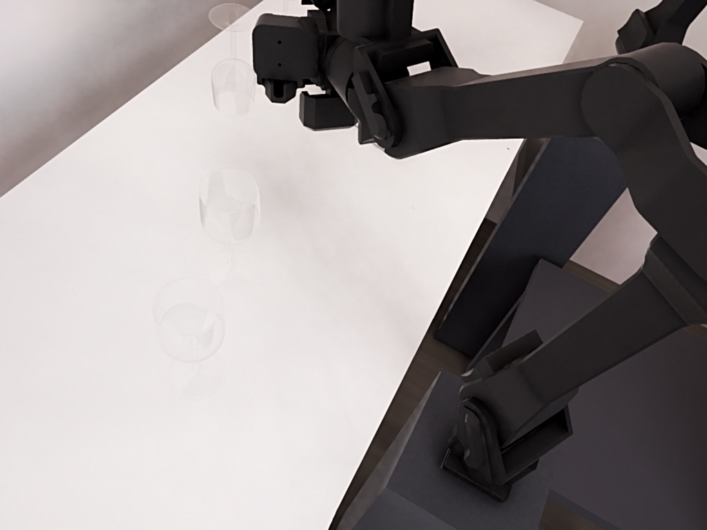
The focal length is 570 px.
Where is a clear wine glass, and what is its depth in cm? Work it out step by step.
Position in the image: (227, 223)
Opposite edges: (201, 228), (257, 228)
Apparent size = 257 − 201 = 56 px
Real size ≈ 5.2 cm
Depth = focal length × real size ÷ apparent size = 570 × 5.2 ÷ 56 = 52.9 cm
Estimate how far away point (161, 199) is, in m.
0.672
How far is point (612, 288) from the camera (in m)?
1.650
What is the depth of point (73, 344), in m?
0.555
